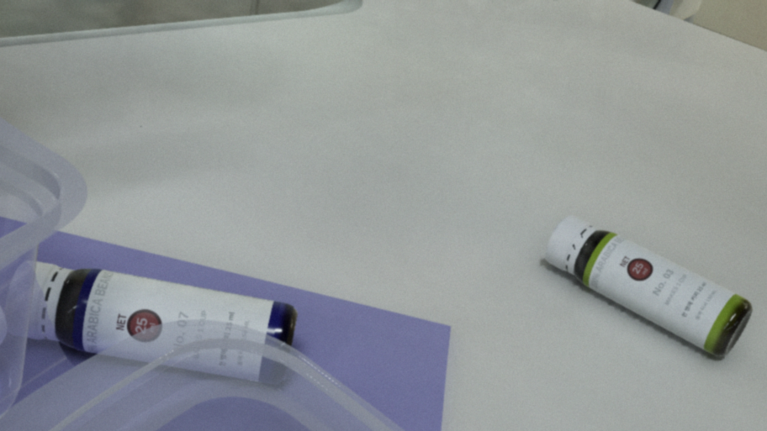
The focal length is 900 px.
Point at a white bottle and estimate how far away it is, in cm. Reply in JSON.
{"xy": [667, 291], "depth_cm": 33.3}
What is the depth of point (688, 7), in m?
1.348
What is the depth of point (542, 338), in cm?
32.1
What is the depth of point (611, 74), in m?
0.642
